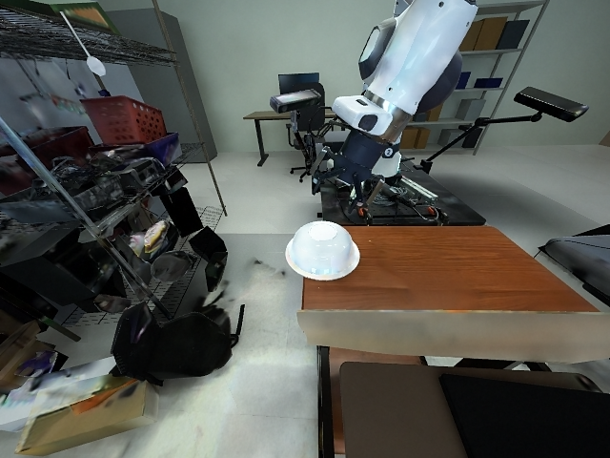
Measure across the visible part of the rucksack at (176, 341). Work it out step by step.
Real size ≈ 27.0 cm
Opposite edges: (174, 318), (181, 377)
Size in the image = √((181 - 174)² + (377 - 318)²) = 59 px
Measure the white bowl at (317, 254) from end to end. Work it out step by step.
Real size ≈ 16.6 cm
Opposite edges: (299, 229), (344, 275)
Size in the image = √((344 - 299)² + (275 - 229)²) = 64 px
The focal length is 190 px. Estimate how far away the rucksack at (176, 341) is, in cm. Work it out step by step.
Depth = focal length · real size / size in the image = 190 · 27.0 / 59 = 86.9 cm
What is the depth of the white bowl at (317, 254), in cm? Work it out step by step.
Depth = focal length · real size / size in the image = 190 · 16.6 / 64 = 49.3 cm
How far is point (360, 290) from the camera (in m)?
0.441
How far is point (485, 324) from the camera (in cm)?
26.1
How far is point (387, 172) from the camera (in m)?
0.874
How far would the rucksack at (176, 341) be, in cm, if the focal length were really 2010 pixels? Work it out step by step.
Depth = focal length · real size / size in the image = 2010 · 27.0 / 59 = 919.8 cm
